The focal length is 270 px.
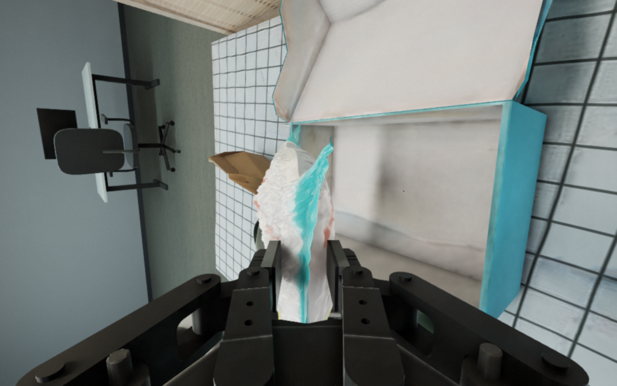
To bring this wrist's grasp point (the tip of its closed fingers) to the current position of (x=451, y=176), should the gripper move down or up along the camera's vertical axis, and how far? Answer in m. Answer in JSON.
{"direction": "up", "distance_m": 0.058}

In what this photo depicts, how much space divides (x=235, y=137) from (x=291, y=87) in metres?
0.369

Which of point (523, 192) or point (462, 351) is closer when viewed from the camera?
point (462, 351)

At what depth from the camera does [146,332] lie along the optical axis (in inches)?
3.09

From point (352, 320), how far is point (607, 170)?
0.309 meters

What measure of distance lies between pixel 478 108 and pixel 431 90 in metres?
0.046

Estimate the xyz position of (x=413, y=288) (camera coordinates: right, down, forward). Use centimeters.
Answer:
(3.9, 3.5, 10.1)

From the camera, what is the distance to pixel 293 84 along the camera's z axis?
405mm

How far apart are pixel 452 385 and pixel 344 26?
45.9 cm

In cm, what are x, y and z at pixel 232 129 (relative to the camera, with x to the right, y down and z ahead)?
(-20.5, -17.0, 74.0)

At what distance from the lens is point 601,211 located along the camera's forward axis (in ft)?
0.819

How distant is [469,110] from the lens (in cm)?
24.5

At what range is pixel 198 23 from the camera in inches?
26.59

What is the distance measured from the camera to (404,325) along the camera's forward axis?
0.105 m

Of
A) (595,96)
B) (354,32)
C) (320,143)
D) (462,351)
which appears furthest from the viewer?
(320,143)

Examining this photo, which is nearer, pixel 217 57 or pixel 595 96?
pixel 595 96

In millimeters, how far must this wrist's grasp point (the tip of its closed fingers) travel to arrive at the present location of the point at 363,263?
242

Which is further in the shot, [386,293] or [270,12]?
[270,12]

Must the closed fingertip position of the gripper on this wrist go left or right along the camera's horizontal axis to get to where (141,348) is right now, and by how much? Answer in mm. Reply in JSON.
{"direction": "left", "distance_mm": 45}

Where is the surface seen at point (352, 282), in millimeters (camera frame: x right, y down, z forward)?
(17, 34, 105)

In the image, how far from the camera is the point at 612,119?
238mm

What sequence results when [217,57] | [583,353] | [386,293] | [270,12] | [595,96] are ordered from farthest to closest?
[217,57] → [270,12] → [583,353] → [595,96] → [386,293]

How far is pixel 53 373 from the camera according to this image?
0.203 feet

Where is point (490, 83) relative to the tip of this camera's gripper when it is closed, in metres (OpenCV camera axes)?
(0.150, -0.126, 0.071)

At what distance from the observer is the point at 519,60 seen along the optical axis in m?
0.215

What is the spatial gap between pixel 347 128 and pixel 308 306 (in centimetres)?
35.2

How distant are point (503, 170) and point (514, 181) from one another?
3.1 centimetres
